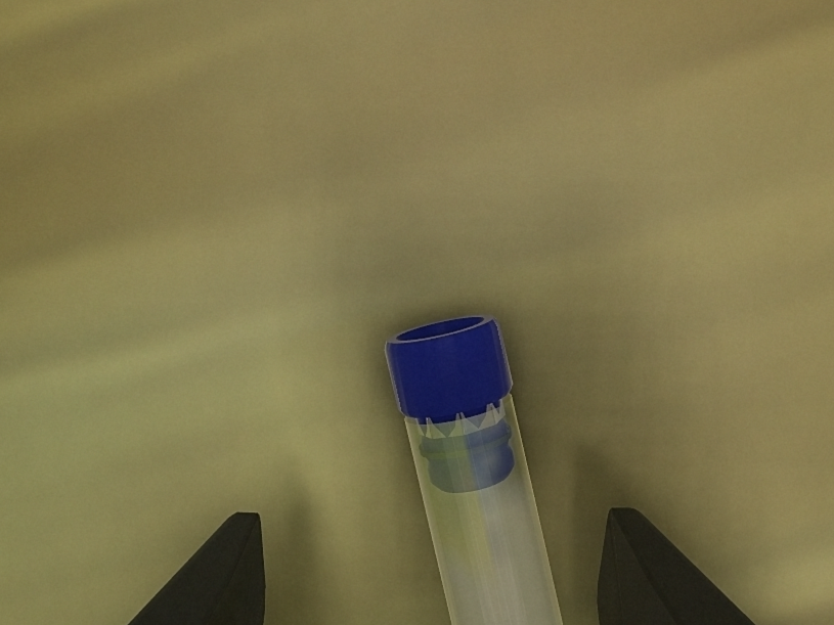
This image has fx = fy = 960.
(1) How far is the blue capped test tube @ (518, 579) from where the fingertips are, in mm?
Solution: 21 millimetres.
(2) how much do i slide the jaws over and up or down so they're lined up on the spot at pixel (449, 158)
Measure in mm.
Solution: Right: 2 millimetres, then up: 29 millimetres.
(3) sideways move needed to align with the spot at pixel (459, 108), in mm?
Solution: Right: 4 millimetres.
(4) fingertips to the spot at pixel (459, 108), forward component along the tool axis only, in mm?
Solution: 51 millimetres.
(5) Am I supposed to move up or down in my camera frame to point at the spot at pixel (459, 108)?
Solution: Up.
(6) how far ahead of the gripper tips is the spot at pixel (449, 158) along its axis
Measure in mm.
Solution: 48 millimetres.
